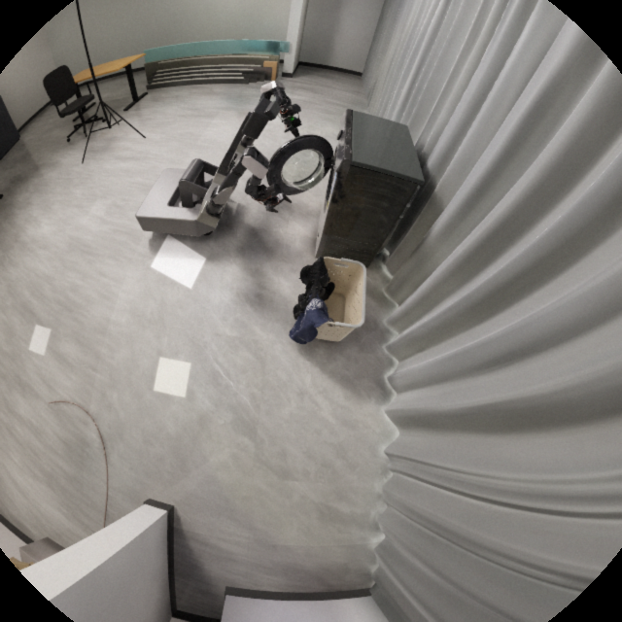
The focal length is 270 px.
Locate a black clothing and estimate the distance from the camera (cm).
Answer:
[304,273], 148.5 cm

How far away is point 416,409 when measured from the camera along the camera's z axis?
44.22 inches

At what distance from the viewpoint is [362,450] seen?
1.389 meters

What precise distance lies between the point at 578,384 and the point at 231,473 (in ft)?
5.017

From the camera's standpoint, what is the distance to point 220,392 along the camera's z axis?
4.613ft

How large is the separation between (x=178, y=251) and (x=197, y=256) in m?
0.161

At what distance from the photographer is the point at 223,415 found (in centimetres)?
135.9

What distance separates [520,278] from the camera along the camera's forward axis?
2.161 ft

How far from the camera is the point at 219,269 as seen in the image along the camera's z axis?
1.694 metres

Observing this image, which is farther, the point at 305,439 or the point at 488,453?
the point at 305,439

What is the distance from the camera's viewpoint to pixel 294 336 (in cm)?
145.4

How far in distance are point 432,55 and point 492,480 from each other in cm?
226.1

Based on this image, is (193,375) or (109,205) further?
(109,205)

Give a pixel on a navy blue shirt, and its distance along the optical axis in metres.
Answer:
[318, 311], 1.293 metres

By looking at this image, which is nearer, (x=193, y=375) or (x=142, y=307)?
(x=193, y=375)

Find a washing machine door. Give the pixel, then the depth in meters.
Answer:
[308,171], 1.476 meters

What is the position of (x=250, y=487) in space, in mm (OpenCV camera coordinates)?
(-330, 960, 1224)

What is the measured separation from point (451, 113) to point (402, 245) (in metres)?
0.888

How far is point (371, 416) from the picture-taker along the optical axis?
147.5 centimetres

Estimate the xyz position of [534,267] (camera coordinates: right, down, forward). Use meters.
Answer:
(0.660, -0.128, 0.599)
